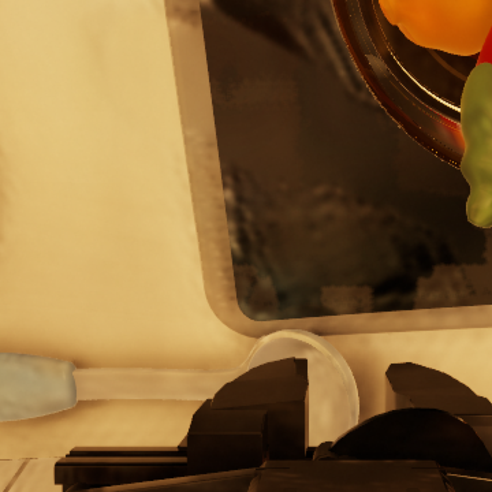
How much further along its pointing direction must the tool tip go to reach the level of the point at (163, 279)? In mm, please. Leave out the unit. 17
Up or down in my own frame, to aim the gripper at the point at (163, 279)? up
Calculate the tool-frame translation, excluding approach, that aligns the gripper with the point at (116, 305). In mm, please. left: 62, up: 24
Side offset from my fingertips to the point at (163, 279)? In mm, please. left: 49
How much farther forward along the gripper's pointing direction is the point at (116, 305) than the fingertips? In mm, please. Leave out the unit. 19
